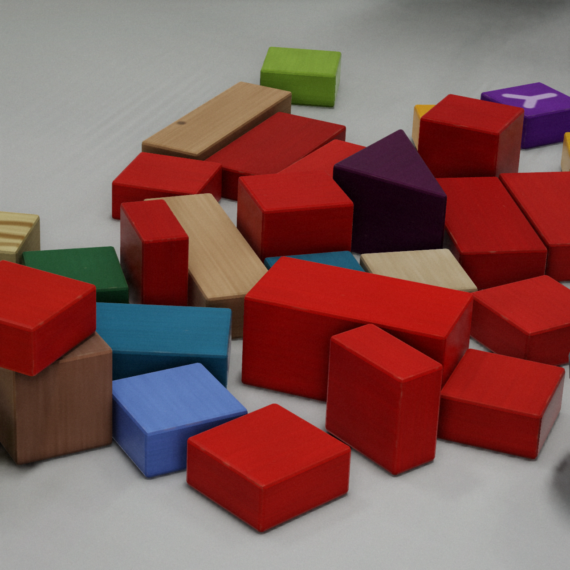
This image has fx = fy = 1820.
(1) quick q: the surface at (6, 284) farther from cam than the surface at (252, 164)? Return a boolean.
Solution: False
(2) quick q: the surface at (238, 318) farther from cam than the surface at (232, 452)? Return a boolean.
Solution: True
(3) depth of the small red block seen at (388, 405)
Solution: 0.467 m.
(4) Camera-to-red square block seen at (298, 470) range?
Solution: 0.448 m.
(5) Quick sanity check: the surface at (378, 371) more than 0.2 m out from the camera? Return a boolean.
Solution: True
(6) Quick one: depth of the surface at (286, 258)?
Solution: I'd estimate 0.525 m.
